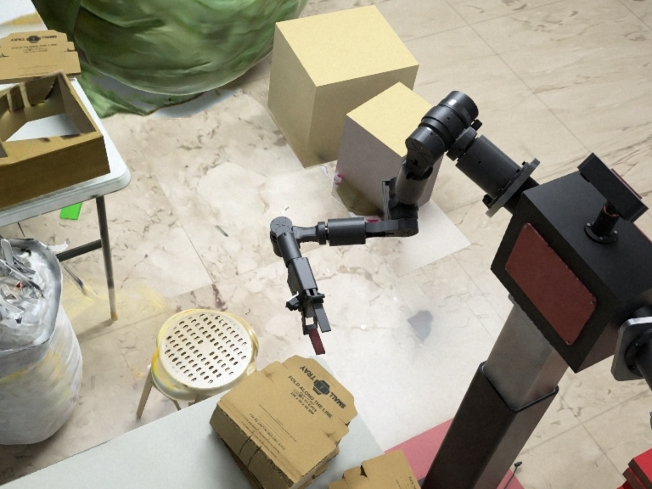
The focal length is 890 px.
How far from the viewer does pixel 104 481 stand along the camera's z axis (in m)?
1.989

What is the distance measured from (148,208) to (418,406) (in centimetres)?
129.4

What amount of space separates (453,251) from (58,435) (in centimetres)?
162.7

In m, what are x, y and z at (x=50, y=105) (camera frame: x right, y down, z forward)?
(-0.818, -0.412, 2.650)

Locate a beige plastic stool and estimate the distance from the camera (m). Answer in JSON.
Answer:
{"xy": [206, 389], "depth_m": 2.507}

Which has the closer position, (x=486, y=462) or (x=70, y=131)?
(x=486, y=462)

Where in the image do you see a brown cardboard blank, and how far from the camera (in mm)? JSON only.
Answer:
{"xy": [300, 421], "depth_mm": 1969}

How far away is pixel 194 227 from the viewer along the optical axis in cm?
344.6

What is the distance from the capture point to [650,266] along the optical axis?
70.10 inches

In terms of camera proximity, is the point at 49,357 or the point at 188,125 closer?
the point at 49,357

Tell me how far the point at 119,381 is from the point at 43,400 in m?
0.426

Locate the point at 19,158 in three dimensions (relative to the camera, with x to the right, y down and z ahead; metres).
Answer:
(-0.816, -0.229, 2.371)

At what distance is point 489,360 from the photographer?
7.307 feet

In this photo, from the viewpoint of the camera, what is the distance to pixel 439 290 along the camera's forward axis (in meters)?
3.398

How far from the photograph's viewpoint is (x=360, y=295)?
3.339 m

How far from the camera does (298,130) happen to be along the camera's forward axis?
366.5cm

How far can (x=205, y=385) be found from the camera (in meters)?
2.513

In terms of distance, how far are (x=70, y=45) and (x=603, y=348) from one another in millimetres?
1910
